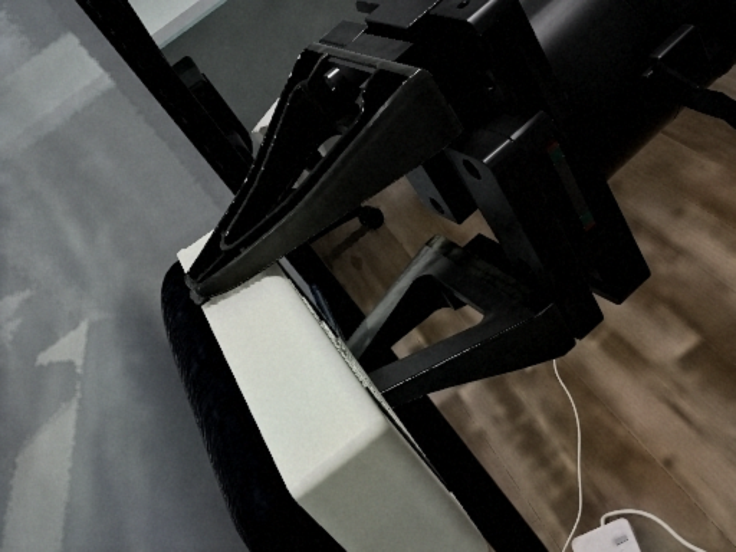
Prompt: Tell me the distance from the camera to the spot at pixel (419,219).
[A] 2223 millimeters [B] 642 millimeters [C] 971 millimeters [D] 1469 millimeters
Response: A

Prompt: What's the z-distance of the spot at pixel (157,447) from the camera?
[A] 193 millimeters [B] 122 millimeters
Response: A

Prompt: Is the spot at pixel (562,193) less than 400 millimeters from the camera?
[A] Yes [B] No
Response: A

